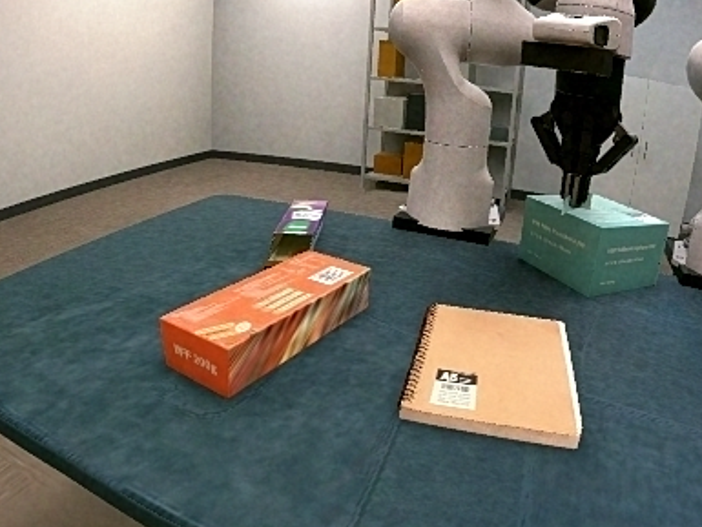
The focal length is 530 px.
Q1. Determine whether the teal box @ (x=551, y=239) is positioned at a distance of less than 100 centimeters from the camera. Yes or no?
A1. yes

Q2. In this image, which is closer: the spot at pixel (x=564, y=423) or the notebook @ (x=467, y=376)?
A2. spot at pixel (x=564, y=423)

Q3. Say which is nearer to the lens: the orange box @ (x=279, y=318) or the spot at pixel (x=53, y=484).
A3. orange box @ (x=279, y=318)

Q4. is the camera less than 40 centimeters away from the spot at pixel (x=427, y=75)
Yes or no?
A4. no

